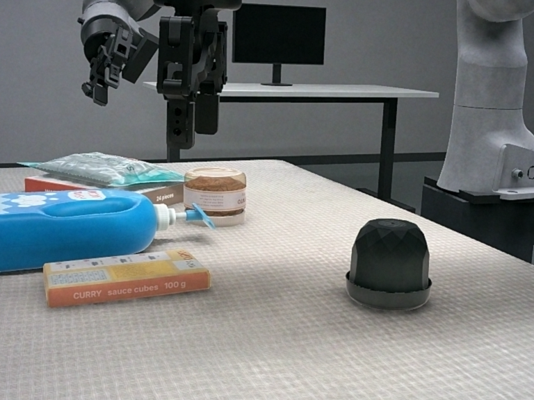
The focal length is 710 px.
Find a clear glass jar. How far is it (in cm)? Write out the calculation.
Pixel: (217, 187)
Endpoints: (183, 192), (246, 192)
Size in the image = 246 - 183 = 63 px
True size: about 8.2 cm
Distance = focal length * true size / size in the image = 710 * 8.2 / 63 = 92.4 cm
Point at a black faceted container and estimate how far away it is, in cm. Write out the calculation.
Pixel: (402, 246)
Endpoints: (351, 253), (429, 257)
Size in the image = sqrt((429 - 351)^2 + (257 - 253)^2) = 78 px
True size: about 7.1 cm
Distance = focal length * true size / size in the image = 710 * 7.1 / 78 = 64.6 cm
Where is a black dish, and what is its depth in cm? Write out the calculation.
Pixel: (373, 299)
Endpoints: (346, 288), (429, 296)
Size in the image = sqrt((429 - 346)^2 + (296 - 288)^2) = 83 px
True size: about 7.6 cm
Distance = focal length * true size / size in the image = 710 * 7.6 / 83 = 65.0 cm
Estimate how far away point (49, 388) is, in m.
0.480
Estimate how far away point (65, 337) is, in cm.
56.2
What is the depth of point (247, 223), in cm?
94.5
